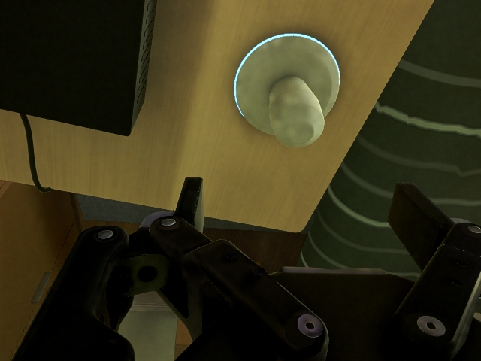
In the wrist camera, up or down from the end effector centerline, how far is the night light at (302,94) (centimeters)? Number only. Use signs: + is up.
Answer: 1.0
In the wrist camera, up or down from the end effector centerline, how far is the point at (31,22) (centimeters)? Number only. Positive means up.
Answer: 7.4
In the wrist camera, up or down from the end effector centerline, how far is the point at (147,13) (centimeters)? Number only. Positive means up.
Answer: 8.1
In the wrist camera, up or down from the end effector centerline, how far is the point at (133,93) (centimeters)? Number only. Use signs: + is up.
Answer: 1.0
Is the night light at (302,94) leftward or rightward of the gripper?
Answer: right
Where does the point at (31,22) sit laterally compared with the fingertips (centimeters)? Number only. Count right as positive.
Answer: -20.4
Before grasping the point at (133,93), does the gripper need to go left?
Answer: Yes.
Determine the axial distance between the fingertips and the night light at (302,94). Answer in centimeters. Number only.
Answer: 19.2
